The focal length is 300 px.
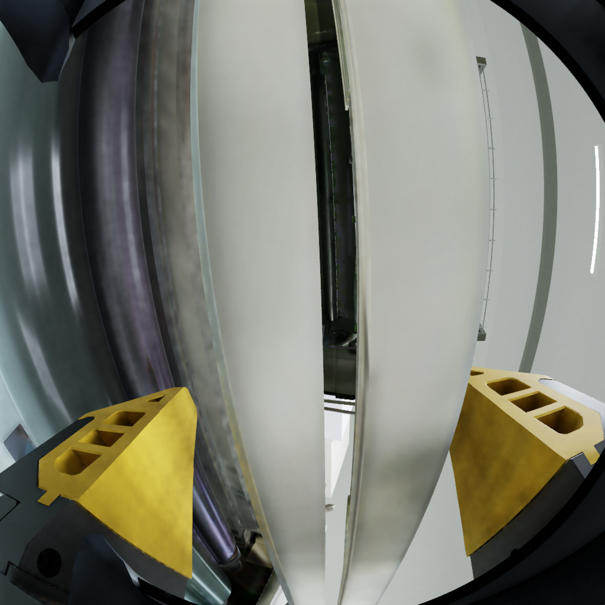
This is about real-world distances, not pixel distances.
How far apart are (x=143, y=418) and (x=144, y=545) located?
34 millimetres

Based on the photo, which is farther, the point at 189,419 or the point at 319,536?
the point at 189,419

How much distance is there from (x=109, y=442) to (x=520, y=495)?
0.101 meters

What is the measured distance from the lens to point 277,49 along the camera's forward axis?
3.0cm

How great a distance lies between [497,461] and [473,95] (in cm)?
7.6

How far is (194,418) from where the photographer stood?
9.6 cm

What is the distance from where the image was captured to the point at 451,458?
3.22 inches

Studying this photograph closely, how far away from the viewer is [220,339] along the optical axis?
45 millimetres

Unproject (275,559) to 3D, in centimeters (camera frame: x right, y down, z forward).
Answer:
(-0.9, 8.8, 7.6)

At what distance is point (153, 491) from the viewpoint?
0.193 ft

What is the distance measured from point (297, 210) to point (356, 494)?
69 mm

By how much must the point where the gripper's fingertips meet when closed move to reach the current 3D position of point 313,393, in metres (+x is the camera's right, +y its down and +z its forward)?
(-0.003, -0.014, -0.049)

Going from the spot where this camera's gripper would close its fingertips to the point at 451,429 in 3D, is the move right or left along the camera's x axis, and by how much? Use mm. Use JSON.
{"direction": "right", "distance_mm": 24}

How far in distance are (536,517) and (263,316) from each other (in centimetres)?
6.9

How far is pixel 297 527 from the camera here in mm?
61

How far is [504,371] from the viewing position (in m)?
0.076

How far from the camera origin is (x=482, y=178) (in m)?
0.035

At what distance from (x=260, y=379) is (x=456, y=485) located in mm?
79

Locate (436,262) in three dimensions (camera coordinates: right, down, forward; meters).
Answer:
(0.019, -0.006, 0.040)

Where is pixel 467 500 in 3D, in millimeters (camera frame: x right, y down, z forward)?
(49, 59, 67)

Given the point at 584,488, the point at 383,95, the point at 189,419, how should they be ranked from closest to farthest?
the point at 584,488
the point at 383,95
the point at 189,419

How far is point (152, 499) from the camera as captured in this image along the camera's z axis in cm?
5.7

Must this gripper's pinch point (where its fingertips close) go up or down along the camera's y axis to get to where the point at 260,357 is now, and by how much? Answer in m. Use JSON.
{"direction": "up", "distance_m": 0.021}

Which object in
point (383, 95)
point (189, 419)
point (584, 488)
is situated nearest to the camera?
point (584, 488)

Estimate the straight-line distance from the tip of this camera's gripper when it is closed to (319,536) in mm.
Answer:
47

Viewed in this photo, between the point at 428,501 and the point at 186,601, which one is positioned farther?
the point at 428,501

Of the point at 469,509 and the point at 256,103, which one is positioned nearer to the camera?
the point at 256,103
